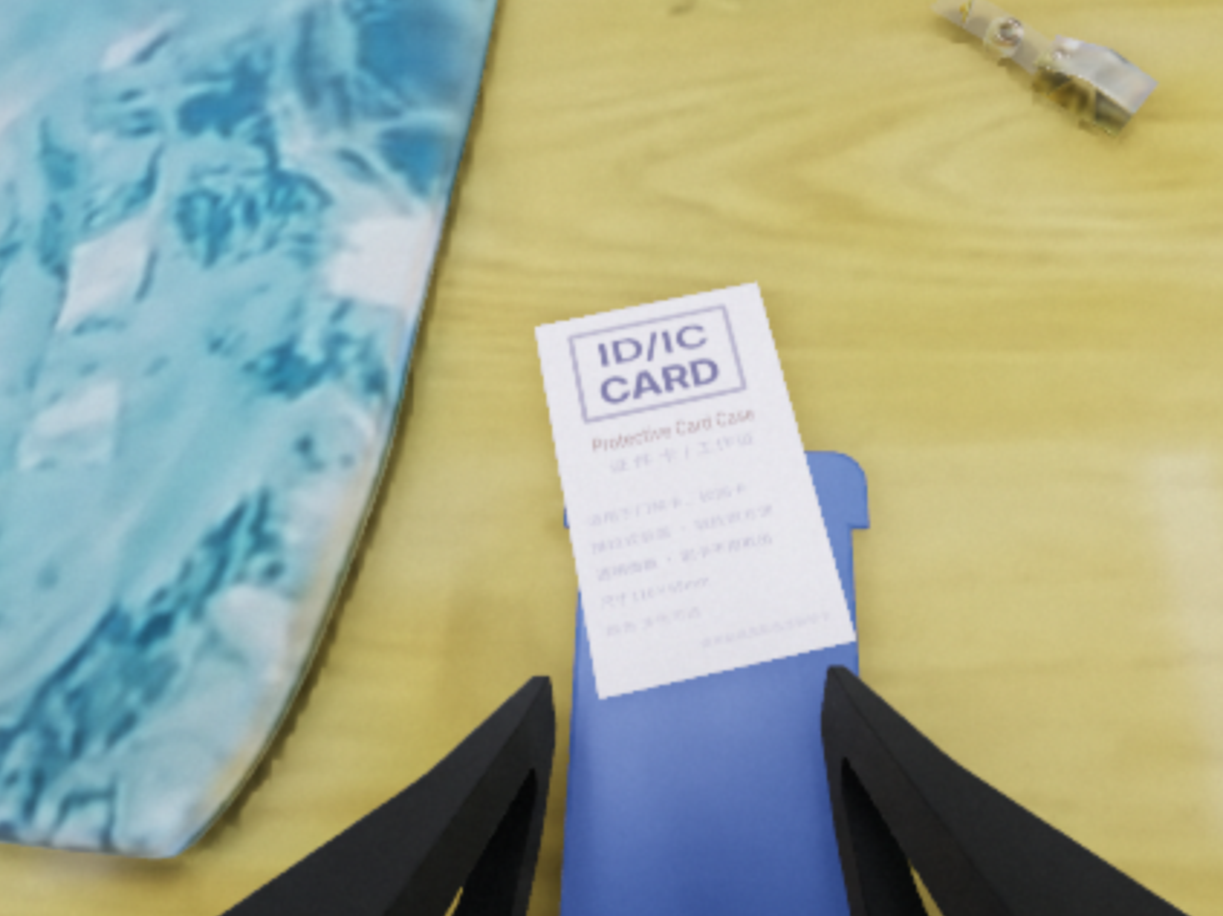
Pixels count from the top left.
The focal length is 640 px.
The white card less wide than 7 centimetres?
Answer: yes
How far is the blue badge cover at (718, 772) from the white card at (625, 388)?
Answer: 8.4 centimetres
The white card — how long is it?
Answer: 8.5 centimetres
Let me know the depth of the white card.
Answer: 14.6 centimetres
